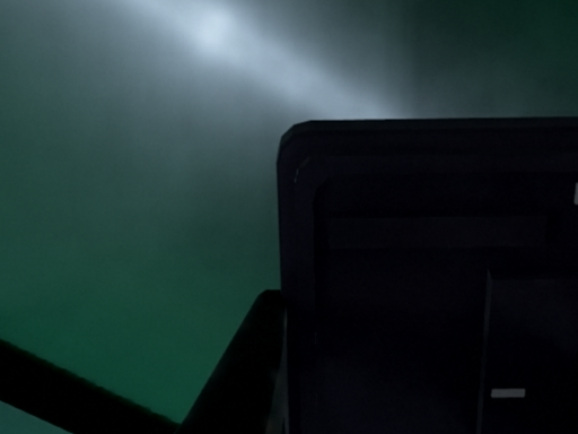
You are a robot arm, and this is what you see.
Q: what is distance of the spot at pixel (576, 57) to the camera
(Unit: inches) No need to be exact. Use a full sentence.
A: Seen from the camera, the spot at pixel (576, 57) lies at a depth of 6 in.
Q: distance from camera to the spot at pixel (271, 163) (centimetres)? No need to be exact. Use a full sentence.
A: The distance from the camera to the spot at pixel (271, 163) is 16 cm.
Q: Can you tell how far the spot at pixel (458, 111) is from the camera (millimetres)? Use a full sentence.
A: From the viewpoint of this photo, the spot at pixel (458, 111) is 151 mm away.
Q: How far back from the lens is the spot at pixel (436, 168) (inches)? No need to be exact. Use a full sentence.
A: The spot at pixel (436, 168) sits 4 in from the camera.
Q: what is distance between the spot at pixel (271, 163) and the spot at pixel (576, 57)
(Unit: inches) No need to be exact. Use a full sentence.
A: The spot at pixel (271, 163) and the spot at pixel (576, 57) are 2 in apart.
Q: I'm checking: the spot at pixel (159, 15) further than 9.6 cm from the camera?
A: Yes.
